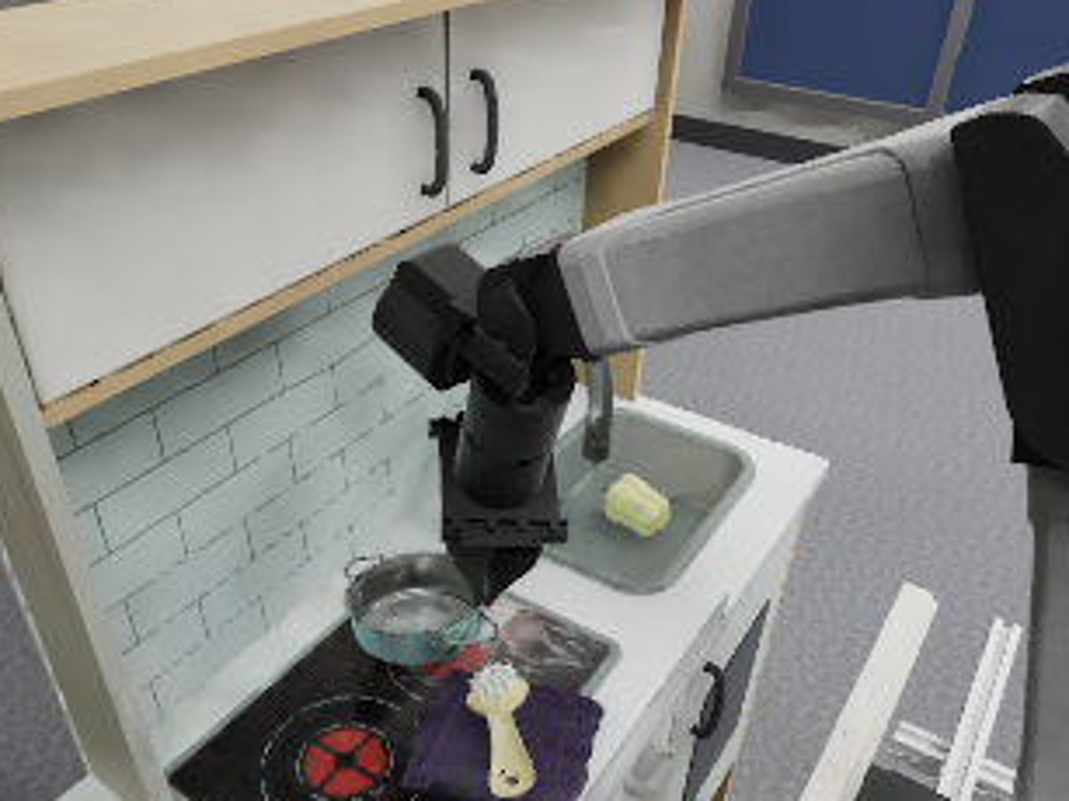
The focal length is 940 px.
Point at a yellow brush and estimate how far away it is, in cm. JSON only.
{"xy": [510, 687], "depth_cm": 60.7}
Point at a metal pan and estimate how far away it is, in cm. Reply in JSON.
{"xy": [433, 597], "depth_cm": 68.9}
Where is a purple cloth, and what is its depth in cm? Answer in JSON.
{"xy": [450, 750], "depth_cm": 59.9}
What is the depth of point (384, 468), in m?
0.760
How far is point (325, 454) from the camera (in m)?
0.687
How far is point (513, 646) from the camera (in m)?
0.691
